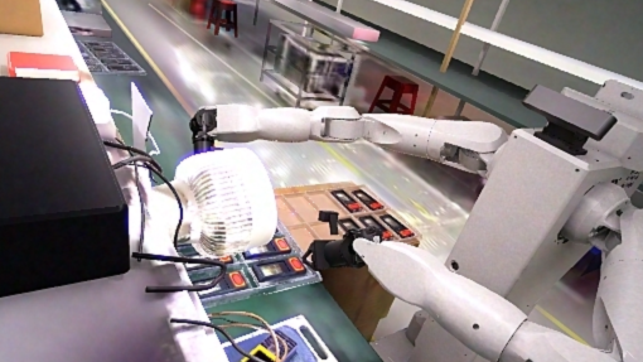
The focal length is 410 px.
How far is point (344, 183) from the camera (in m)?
1.562
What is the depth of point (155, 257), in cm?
34.4
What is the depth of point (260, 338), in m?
0.807
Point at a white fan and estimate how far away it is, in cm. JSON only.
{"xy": [237, 203], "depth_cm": 54.0}
